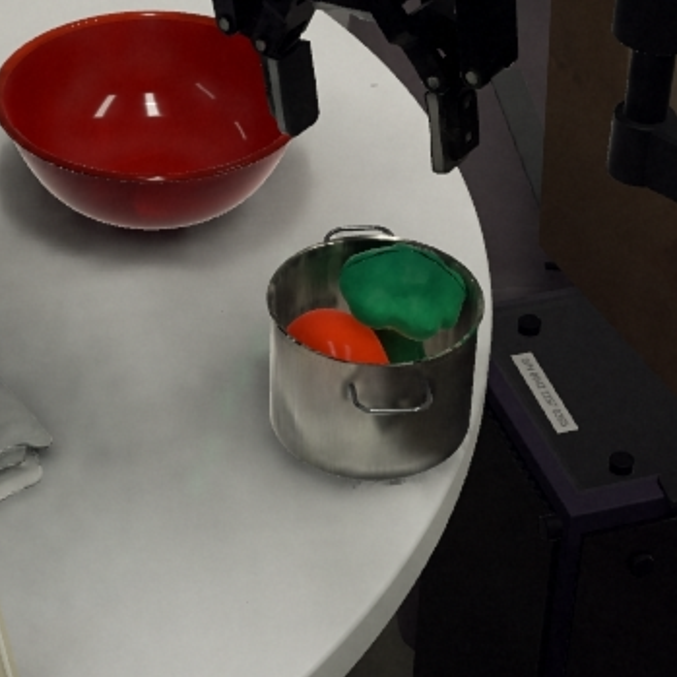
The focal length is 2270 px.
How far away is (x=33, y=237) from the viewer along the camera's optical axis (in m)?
1.12

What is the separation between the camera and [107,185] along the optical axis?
1.07 metres

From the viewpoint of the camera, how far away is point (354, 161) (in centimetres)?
118.1

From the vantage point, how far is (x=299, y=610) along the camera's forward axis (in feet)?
3.01

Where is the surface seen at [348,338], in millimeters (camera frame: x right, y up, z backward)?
(4, 0, -969)

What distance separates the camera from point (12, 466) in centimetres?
97.3

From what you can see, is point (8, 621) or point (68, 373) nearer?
point (8, 621)

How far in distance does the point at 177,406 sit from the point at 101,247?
12.9 centimetres

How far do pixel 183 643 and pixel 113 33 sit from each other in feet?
1.31

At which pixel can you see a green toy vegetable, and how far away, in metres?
(379, 291), 0.973 metres

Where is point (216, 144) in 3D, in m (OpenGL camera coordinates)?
(-0.063, 0.101, -1.174)

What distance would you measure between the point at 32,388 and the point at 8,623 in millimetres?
148

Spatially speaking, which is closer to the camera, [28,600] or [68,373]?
[28,600]

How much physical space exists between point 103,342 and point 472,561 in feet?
1.57

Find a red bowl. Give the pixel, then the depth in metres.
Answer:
[84, 119], 1.177 metres

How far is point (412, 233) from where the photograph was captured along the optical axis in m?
1.13

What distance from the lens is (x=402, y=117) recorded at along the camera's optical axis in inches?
47.92

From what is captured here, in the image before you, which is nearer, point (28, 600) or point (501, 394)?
point (28, 600)

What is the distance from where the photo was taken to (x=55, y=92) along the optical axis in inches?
45.99
